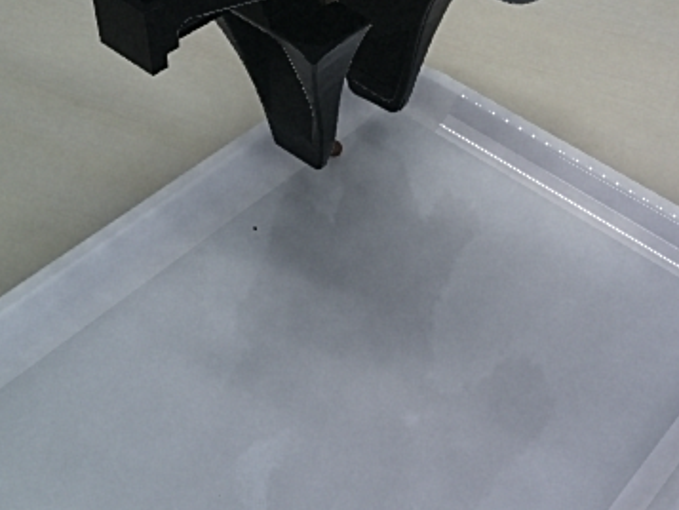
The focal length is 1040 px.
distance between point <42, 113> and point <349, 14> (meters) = 0.150
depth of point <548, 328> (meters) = 0.322
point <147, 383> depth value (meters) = 0.311
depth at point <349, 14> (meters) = 0.293
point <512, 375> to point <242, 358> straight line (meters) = 0.081
